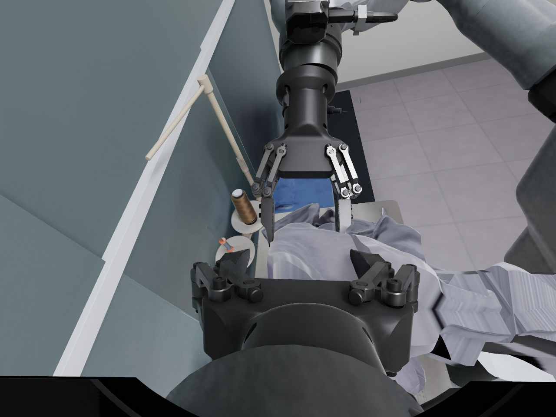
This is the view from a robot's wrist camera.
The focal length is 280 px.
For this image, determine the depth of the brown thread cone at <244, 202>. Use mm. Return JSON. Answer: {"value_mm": 811}
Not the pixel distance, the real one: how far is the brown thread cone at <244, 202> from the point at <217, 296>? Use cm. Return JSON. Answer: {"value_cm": 69.7}
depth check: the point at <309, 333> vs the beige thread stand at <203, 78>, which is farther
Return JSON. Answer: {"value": "beige thread stand at <203, 78>"}
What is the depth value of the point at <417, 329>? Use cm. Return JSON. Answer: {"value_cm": 20.0}
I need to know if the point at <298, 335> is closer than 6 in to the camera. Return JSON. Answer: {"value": true}
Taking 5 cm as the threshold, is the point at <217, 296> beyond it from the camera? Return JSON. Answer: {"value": true}
